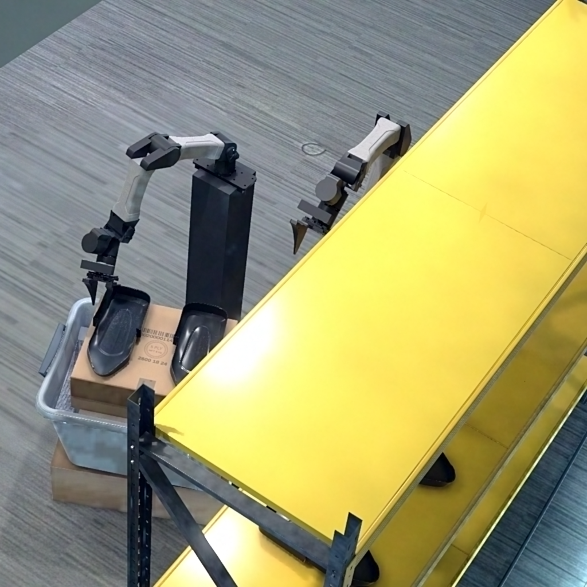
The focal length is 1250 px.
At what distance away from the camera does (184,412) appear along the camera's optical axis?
94.43 inches

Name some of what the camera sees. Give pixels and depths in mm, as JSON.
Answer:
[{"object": "black tray", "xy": [122, 323], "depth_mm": 3679}]

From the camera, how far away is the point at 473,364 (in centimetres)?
254.9

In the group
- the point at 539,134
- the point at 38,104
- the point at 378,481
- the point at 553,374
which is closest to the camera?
the point at 378,481

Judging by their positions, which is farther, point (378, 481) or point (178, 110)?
point (178, 110)

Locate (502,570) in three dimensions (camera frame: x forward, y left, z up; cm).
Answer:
(393.3, -65.8, -87.3)

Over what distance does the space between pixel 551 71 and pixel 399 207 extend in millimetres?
702

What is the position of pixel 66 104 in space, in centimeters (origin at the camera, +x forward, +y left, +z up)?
(525.5, 95.7, 79.7)

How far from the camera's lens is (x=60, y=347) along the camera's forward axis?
12.088ft

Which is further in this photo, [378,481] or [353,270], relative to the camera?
[353,270]

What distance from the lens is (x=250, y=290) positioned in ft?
15.211

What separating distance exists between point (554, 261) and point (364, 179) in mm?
2395

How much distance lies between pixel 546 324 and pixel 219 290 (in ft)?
3.536

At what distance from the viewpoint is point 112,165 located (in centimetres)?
502.3

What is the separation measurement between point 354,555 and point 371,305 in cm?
60.7

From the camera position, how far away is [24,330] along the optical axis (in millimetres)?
4399

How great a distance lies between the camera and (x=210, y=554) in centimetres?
250.0

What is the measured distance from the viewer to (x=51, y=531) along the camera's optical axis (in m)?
3.867
